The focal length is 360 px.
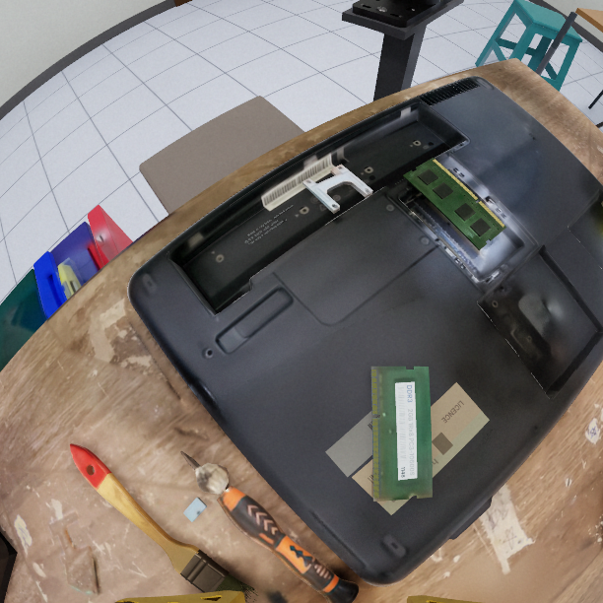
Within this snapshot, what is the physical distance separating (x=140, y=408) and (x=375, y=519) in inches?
6.16

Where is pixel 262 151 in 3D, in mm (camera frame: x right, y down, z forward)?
(-77, -283, 642)

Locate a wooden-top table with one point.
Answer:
(548, 56)

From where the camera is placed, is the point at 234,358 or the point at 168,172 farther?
the point at 168,172

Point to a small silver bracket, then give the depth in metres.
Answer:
(331, 183), 0.234 metres

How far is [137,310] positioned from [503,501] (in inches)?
10.04

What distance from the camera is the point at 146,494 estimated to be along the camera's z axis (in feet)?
0.623

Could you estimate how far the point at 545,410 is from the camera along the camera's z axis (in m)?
0.164

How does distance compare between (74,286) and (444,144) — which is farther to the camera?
(74,286)

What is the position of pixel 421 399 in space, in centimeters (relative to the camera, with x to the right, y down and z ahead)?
(6.0, 4.8, 17.0)

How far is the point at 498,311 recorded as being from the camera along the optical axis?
7.62 inches

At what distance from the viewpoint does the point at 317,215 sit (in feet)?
0.754

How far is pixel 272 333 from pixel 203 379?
4.4 cm

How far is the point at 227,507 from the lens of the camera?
0.562 feet

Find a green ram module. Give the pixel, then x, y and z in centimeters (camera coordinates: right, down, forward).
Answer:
(397,429), at (4.7, 6.2, 16.5)

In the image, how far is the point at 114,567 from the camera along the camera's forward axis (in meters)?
0.173

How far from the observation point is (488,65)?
1.032 feet

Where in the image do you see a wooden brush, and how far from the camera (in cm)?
[204, 576], 16.4 cm

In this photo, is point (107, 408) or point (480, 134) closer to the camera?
point (107, 408)

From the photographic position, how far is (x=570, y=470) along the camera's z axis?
6.93 inches

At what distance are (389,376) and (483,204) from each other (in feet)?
0.425
